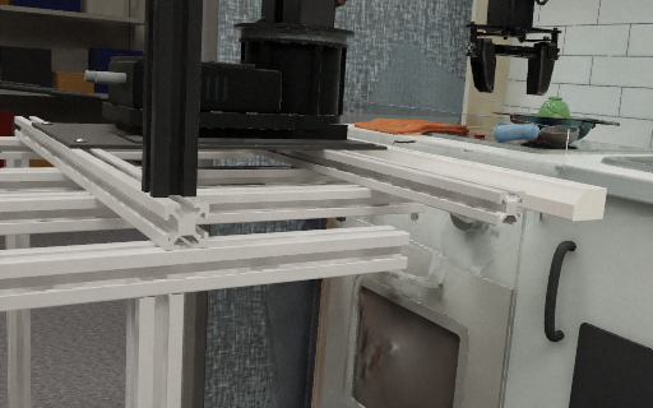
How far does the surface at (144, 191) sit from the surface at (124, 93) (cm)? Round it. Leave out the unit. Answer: 24
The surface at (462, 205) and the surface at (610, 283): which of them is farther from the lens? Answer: surface at (610, 283)
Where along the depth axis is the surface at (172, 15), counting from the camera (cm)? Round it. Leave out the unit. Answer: 30
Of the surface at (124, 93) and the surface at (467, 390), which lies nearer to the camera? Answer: surface at (124, 93)
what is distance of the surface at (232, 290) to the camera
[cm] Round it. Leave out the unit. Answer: 100
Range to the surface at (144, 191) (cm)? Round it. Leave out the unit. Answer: 32
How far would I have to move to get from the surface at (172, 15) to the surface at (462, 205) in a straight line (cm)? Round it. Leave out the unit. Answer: 21
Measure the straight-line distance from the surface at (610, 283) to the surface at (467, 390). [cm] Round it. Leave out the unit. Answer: 21
